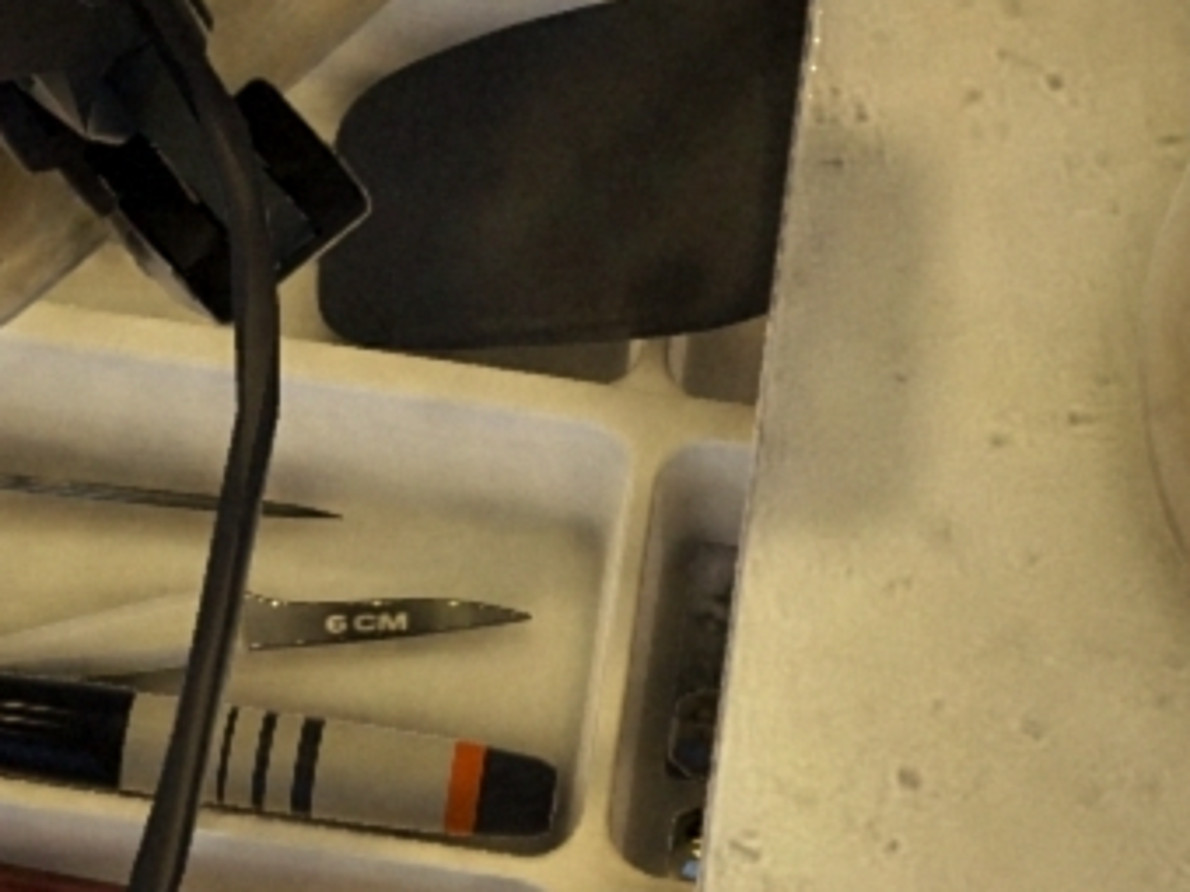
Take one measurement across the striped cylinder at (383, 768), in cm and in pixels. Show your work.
Real size ≈ 1.9 cm
Edge pixels: (376, 824), (390, 727)
Apparent size = √((390 - 376)² + (824 - 727)²) = 98 px
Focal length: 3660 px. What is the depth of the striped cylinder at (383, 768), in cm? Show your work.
Distance = focal length × real size / apparent size = 3660 × 1.9 / 98 = 71.0 cm
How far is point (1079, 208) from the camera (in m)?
0.624
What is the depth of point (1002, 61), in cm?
63.6
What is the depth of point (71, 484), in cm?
75.8
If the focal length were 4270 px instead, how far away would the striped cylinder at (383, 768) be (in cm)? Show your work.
Distance = focal length × real size / apparent size = 4270 × 1.9 / 98 = 82.8 cm
